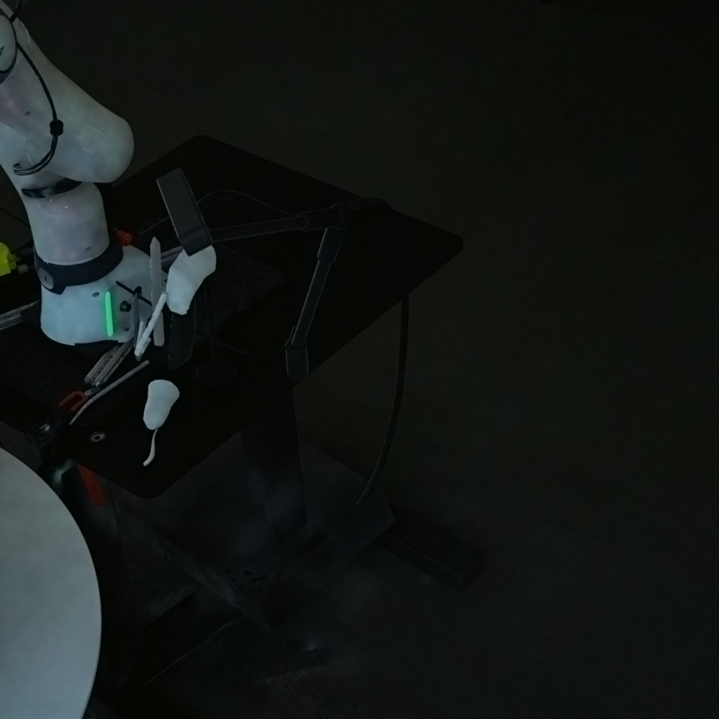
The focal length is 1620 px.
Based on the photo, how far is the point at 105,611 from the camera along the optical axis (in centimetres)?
276.7

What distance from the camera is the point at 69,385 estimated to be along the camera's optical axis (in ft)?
7.917

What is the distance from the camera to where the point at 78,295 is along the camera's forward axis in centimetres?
241.5

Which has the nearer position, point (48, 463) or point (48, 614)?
point (48, 614)

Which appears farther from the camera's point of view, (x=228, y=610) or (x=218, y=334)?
(x=228, y=610)

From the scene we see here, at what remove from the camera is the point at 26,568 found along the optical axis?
2.166m

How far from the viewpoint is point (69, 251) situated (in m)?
2.366

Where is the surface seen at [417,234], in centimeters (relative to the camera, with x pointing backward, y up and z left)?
(-270.8, 20.8, -9.7)

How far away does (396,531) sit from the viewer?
3202 millimetres

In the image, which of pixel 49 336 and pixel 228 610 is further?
pixel 228 610

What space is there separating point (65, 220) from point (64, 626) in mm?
600

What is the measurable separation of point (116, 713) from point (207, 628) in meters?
0.236

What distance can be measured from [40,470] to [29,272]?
447 millimetres

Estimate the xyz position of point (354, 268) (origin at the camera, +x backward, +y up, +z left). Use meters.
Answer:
(-2.644, 0.148, 0.007)

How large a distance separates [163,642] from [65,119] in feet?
3.840

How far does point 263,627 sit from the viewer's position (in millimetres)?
3007

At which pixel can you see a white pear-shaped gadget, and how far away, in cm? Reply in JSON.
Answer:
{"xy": [159, 393], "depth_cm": 236.5}

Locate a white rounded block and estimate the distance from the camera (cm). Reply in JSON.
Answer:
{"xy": [179, 293], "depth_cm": 225.6}

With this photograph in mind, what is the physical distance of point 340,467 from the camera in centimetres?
320.6
